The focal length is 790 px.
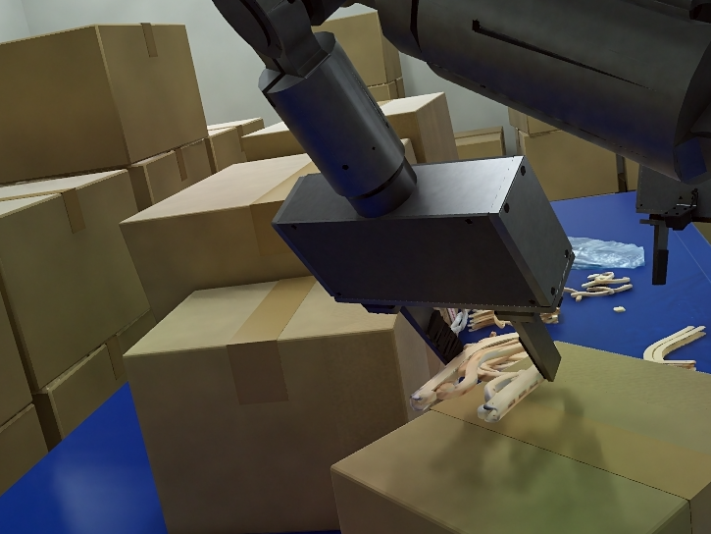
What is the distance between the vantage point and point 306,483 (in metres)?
0.743

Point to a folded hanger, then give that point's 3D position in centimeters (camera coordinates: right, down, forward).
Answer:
(520,384), at (10.8, 7.7, 51.6)

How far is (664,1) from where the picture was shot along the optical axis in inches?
9.35

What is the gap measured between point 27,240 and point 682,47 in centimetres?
146.2

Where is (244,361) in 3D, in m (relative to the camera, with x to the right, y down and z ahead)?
(-0.101, 0.086, 0.716)

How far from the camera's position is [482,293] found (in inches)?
17.95

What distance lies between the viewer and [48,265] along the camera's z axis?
1.553 metres

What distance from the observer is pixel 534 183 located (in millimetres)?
422

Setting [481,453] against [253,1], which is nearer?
[253,1]

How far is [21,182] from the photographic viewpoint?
2.018 m

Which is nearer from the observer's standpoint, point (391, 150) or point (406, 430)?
point (391, 150)

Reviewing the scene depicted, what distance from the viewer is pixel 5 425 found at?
137.0 cm

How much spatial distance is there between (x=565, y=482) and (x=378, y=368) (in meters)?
0.255

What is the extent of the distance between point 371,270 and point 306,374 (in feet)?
0.805

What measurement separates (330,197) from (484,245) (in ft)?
0.360

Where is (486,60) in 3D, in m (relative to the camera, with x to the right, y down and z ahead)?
(0.048, -0.075, 0.284)

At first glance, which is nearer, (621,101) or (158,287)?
(621,101)

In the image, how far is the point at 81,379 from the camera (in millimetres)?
1608

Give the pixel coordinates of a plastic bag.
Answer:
(598, 254)

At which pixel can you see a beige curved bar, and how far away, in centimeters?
(686, 339), 103.5 centimeters
